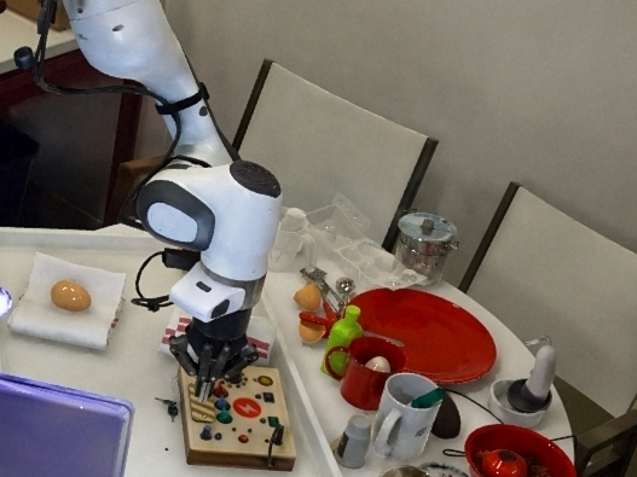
[request] Check: the folded white towel located at (97,325) nearer than 10 feet to camera?
[reply] Yes.
[request] Next, the distance between the folded white towel located at (97,325) and the grey tapered container located at (357,440). Give it in feet. Just the number.
[reply] 1.4
[request] 2.8 feet: is the printed mug located at (398,441) farther than that from the camera?
[reply] Yes.
